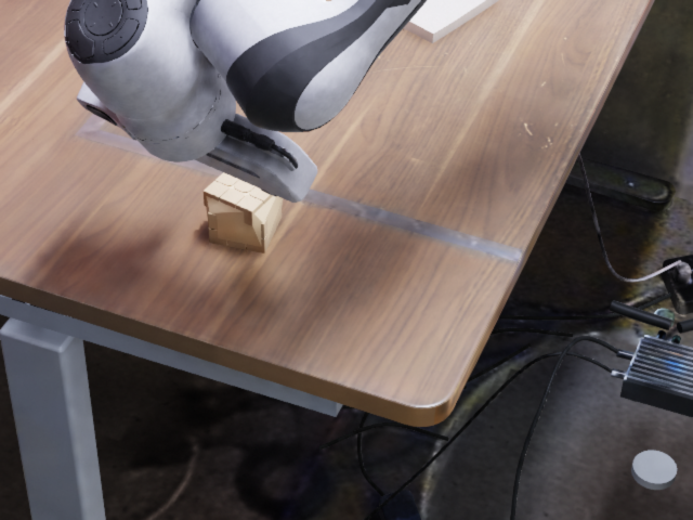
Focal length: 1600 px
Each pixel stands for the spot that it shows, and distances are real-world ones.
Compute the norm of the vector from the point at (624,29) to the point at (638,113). Approximately 1.10 m.
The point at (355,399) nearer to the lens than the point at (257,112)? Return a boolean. False
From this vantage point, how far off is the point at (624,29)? Approximately 1.78 m.
